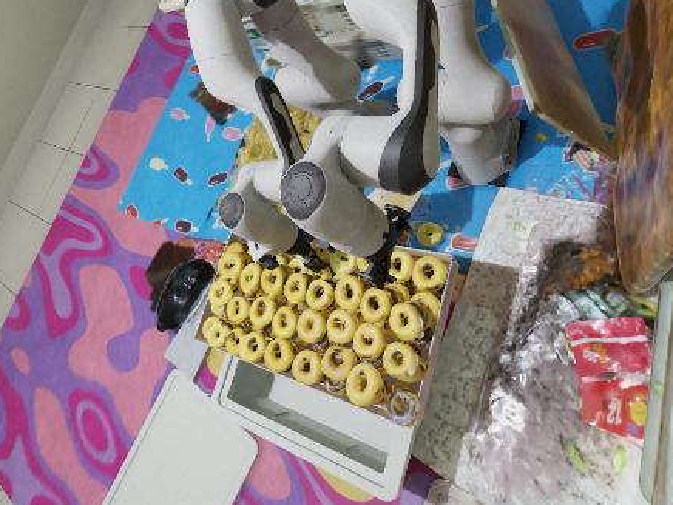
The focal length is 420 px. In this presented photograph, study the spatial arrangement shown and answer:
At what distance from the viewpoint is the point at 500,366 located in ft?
3.318

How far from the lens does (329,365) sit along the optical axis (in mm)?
949

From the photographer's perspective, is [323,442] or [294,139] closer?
[294,139]

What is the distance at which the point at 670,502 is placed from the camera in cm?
56.9

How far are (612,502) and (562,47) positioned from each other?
3.668ft

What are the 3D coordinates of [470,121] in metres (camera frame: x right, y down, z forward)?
(0.285, -0.279, 0.865)

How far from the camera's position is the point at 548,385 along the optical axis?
943 millimetres

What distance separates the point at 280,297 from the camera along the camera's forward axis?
1.141m

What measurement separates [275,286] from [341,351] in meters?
0.257

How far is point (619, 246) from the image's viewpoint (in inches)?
35.27

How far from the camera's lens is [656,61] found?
652mm

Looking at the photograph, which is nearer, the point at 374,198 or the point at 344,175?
the point at 344,175

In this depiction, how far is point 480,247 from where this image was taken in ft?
3.674

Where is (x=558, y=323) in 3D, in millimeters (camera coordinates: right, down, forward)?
(514, 164, 940)

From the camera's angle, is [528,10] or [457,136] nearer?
[457,136]

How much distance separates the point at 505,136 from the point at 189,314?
47.64 inches

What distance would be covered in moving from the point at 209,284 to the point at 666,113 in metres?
1.401
